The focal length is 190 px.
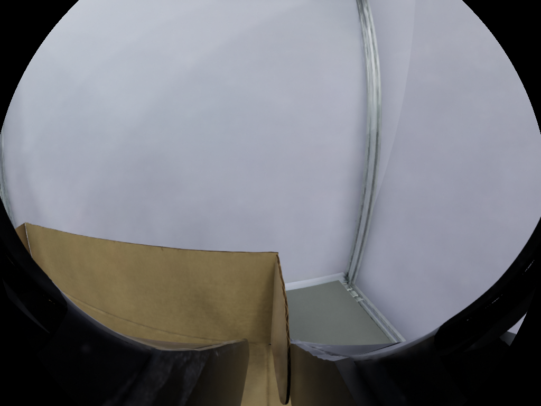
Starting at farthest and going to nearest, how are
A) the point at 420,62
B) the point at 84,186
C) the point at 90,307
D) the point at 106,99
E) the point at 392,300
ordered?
the point at 392,300 > the point at 84,186 > the point at 106,99 > the point at 420,62 > the point at 90,307

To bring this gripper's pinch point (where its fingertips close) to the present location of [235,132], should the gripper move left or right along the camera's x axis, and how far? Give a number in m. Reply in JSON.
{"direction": "left", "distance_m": 0.068}

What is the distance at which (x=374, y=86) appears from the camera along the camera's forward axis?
36.8 centimetres

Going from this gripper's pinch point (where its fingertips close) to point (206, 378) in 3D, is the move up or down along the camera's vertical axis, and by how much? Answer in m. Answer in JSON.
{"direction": "up", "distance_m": 0.024}

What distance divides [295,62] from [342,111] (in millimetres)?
160

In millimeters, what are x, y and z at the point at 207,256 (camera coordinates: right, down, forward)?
(-30, 25, 85)

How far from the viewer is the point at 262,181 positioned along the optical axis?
40.8cm

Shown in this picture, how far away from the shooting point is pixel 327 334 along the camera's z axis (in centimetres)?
31.9

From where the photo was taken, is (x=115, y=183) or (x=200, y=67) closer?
(x=200, y=67)

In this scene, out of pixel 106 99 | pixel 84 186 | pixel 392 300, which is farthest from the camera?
pixel 392 300

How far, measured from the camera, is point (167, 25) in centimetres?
25.1

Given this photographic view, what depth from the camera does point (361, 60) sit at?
371mm

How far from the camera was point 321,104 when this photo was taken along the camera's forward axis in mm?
387

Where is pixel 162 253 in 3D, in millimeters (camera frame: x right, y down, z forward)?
(-55, 26, 84)

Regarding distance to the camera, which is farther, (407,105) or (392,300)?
(392,300)

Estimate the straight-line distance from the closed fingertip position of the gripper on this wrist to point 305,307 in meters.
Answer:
0.388

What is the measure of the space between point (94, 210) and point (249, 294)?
479 millimetres

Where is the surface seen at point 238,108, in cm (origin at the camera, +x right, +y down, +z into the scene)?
(-6.5, -19.1, 35.2)

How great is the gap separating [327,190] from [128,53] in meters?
0.581

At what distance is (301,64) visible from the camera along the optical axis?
1.146 feet

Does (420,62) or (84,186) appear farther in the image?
(84,186)

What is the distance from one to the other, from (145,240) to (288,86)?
475mm

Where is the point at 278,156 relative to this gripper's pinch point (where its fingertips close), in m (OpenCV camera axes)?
(0.018, -0.156, 0.332)

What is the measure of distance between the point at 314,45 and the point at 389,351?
515mm

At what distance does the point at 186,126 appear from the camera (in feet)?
1.111

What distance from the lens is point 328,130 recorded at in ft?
1.341

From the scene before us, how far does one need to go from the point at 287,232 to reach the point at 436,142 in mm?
390
